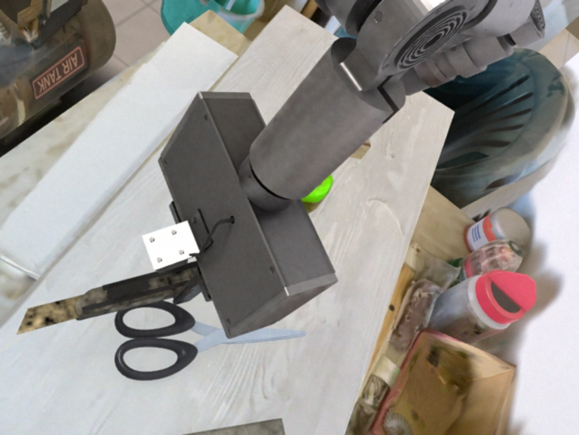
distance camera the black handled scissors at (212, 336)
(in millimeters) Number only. 498
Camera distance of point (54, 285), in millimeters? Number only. 475
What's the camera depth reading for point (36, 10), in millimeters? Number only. 1109
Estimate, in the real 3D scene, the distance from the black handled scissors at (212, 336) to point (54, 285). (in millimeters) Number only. 150
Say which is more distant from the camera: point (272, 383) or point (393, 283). point (393, 283)
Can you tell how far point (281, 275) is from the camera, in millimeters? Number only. 313
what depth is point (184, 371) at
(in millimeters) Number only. 478
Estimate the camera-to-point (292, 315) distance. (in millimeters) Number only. 551
